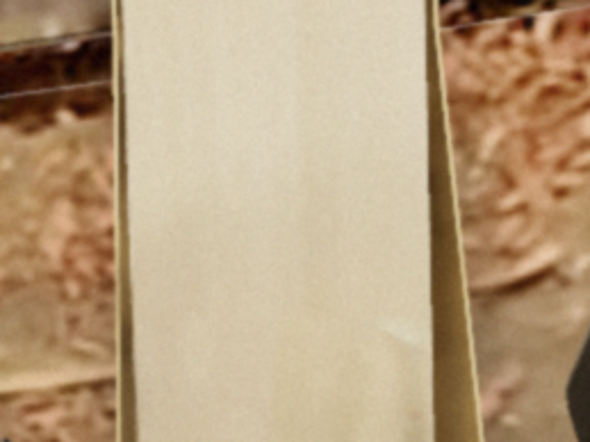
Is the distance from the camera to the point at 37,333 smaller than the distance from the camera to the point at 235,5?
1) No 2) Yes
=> 1
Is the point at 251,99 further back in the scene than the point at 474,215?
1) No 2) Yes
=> 1
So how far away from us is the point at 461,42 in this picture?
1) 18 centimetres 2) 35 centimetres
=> 1
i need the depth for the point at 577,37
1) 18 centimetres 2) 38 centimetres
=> 1
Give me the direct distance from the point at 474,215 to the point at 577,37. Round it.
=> 4 centimetres.
